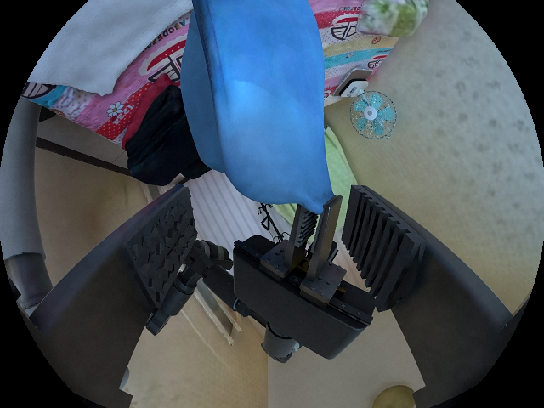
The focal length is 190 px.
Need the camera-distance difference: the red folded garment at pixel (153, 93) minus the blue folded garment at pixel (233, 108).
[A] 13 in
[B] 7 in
A
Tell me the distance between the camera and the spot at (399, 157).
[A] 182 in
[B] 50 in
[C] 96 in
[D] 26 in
B
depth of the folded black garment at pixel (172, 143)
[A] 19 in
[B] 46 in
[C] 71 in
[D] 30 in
A
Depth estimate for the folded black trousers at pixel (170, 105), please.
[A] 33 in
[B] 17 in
B
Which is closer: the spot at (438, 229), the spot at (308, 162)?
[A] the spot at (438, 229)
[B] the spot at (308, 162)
B
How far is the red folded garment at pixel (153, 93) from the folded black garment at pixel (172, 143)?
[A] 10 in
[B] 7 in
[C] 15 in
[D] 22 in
B
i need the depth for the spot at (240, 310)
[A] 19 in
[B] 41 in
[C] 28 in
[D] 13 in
D
